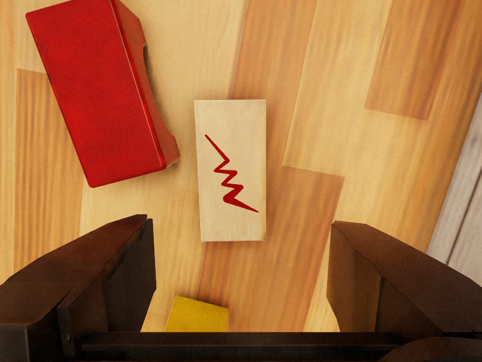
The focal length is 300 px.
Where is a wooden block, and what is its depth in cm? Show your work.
Location: (239, 205)
Endpoints: (230, 100), (231, 241)
Size in pixels = sqrt((231 - 230)^2 + (241 - 100)^2) = 141 px
Physical size ≈ 5.9 cm
Distance = focal length * physical size / size in pixels = 300 * 5.9 / 141 = 12.6 cm
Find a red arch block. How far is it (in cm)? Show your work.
Location: (119, 126)
Endpoints: (57, 102), (146, 75)
Size in pixels = sqrt((146 - 57)^2 + (102 - 75)^2) = 93 px
Physical size ≈ 3.1 cm
Distance = focal length * physical size / size in pixels = 300 * 3.1 / 93 = 10.0 cm
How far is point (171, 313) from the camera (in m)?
0.139
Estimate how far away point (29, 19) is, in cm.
9.7
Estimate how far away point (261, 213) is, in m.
0.128
